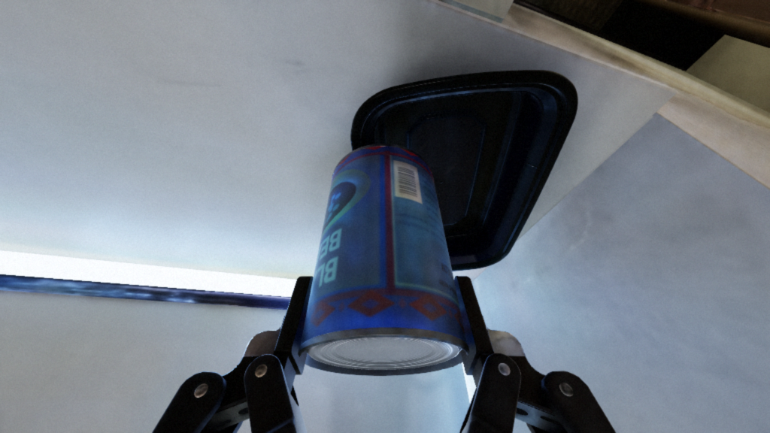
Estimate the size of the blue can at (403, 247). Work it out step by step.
Actual size ≈ 12.8 cm
Opposite edges: (379, 375), (421, 157)
Apparent size = √((421 - 379)² + (375 - 157)²) = 222 px
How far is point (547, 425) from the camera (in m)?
0.09
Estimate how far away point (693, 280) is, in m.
0.18
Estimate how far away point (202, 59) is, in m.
0.17
